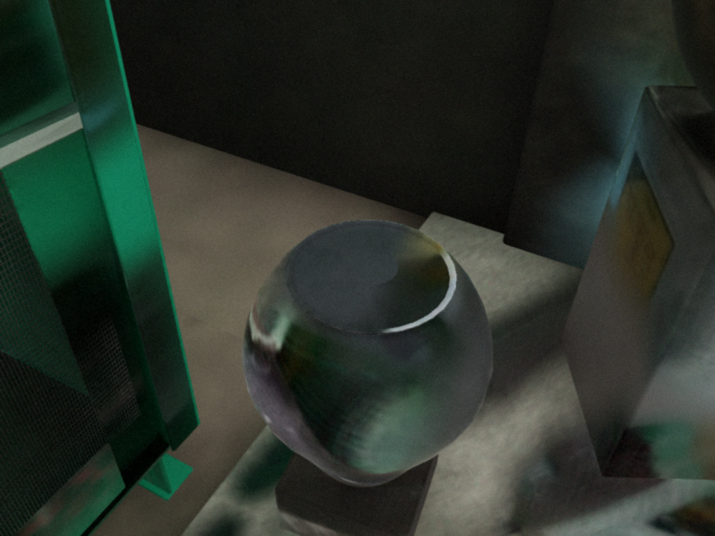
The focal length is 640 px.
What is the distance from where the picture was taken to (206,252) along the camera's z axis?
92.9cm

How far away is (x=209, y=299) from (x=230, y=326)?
62 mm

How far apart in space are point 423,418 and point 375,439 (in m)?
0.033

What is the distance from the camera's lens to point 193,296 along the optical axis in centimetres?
86.0

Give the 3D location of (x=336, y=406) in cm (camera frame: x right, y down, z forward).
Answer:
(-1.3, 8.5, 39.4)

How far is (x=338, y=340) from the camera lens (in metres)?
0.389

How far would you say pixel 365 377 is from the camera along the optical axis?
1.270 ft

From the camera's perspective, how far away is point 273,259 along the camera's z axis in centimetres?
92.2

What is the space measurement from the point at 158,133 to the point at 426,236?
34.34 inches

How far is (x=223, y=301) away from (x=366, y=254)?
1.507 feet

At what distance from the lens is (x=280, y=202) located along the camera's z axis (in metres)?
1.030

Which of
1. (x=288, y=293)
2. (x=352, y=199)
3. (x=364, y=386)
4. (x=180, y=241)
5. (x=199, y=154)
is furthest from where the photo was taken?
(x=199, y=154)

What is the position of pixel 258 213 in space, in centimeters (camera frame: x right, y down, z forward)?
(-15.6, -8.5, 100.4)

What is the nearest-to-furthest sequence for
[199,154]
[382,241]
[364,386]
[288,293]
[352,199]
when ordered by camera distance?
1. [364,386]
2. [288,293]
3. [382,241]
4. [352,199]
5. [199,154]

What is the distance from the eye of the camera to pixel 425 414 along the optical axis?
0.401 m

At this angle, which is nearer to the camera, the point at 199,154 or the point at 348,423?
the point at 348,423

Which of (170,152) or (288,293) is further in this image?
(170,152)

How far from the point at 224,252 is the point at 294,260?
515 millimetres

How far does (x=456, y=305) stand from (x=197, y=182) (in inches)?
29.64

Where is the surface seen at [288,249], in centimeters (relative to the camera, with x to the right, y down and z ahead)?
(-10.2, -2.7, 93.9)

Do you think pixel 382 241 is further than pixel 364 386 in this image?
Yes

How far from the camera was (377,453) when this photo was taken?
408 millimetres

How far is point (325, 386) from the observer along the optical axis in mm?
393
